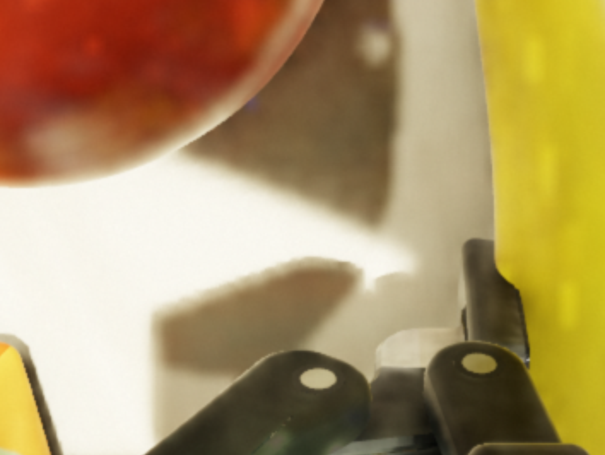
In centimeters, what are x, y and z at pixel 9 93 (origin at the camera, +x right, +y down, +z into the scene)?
(-2.6, -1.2, 9.9)

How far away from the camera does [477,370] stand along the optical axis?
12.2cm

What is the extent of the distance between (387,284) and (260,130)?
0.033m

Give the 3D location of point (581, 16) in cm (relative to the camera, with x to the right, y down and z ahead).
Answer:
(3.3, -2.5, 12.7)

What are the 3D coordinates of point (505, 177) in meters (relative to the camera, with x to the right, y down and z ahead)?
(0.027, -0.007, 0.144)

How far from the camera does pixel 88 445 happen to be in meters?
0.197

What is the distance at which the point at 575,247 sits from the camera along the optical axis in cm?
13.8

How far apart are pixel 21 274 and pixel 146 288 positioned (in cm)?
2.1

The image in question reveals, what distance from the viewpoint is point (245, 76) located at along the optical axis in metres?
0.116

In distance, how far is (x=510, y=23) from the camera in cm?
13.4

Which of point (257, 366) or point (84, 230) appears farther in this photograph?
point (84, 230)

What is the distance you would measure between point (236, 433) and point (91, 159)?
0.106ft

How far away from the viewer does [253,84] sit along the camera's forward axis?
0.398 ft

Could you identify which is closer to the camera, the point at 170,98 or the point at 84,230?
the point at 170,98

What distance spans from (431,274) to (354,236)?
0.014 m

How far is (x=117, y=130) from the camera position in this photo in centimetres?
11.0

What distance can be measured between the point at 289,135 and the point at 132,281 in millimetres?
38

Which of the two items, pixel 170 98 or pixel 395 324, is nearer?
pixel 170 98

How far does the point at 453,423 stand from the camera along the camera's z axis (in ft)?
0.372

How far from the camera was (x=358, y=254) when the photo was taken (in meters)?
0.178

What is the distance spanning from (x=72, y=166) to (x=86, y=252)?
6.9 centimetres
